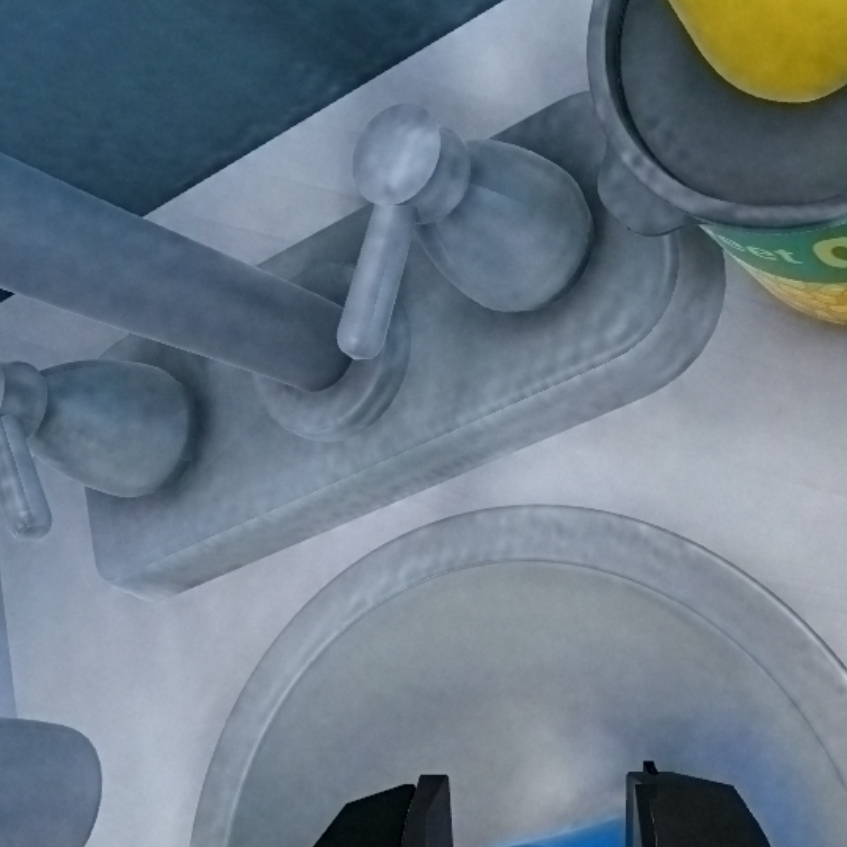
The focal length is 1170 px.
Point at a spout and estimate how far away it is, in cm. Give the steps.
Position in the image: (192, 289)
Edges: (39, 302), (77, 188)
Size in the image = sqrt((77 - 39)^2 + (302 - 188)^2) = 120 px
Real size ≈ 1.8 cm
Distance from the camera = focal length * real size / size in the image = 1170 * 1.8 / 120 = 17.6 cm
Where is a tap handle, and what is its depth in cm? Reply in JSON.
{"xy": [523, 206], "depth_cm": 19.7}
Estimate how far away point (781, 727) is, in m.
0.237
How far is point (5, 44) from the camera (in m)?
0.233
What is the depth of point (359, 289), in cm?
18.5
